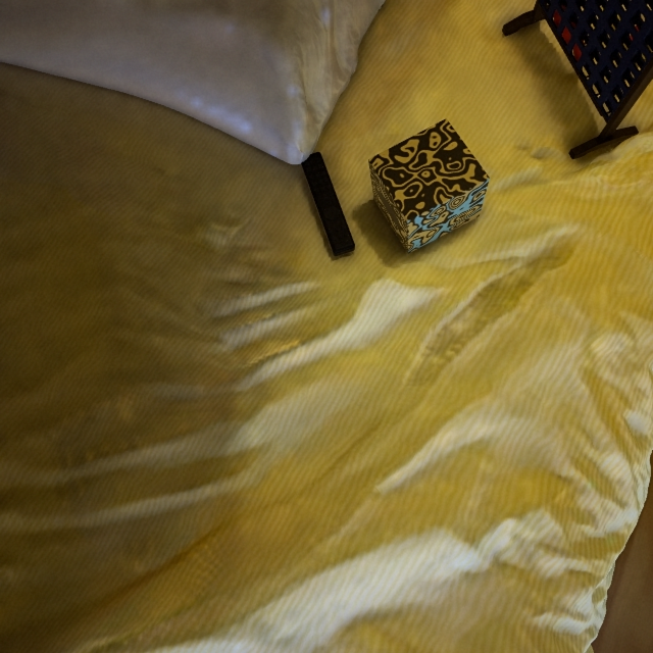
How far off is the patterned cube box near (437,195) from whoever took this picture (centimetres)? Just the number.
68.1
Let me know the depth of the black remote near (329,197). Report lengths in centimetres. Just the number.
78.3
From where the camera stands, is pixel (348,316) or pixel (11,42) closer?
pixel (348,316)
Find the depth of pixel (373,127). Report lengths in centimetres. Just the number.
84.7
